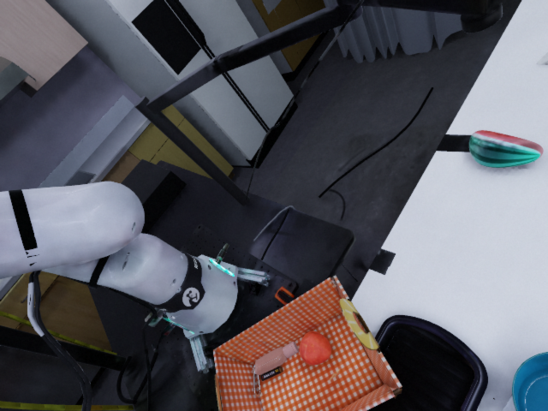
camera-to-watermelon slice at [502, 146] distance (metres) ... 0.535
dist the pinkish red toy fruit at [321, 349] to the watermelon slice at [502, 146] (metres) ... 0.490
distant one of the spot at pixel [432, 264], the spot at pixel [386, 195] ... spot at pixel [386, 195]
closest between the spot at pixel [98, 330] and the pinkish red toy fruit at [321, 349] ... pinkish red toy fruit at [321, 349]
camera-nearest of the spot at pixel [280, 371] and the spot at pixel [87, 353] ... spot at pixel [280, 371]
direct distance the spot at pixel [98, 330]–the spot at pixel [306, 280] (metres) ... 1.910
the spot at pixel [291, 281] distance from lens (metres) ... 0.630
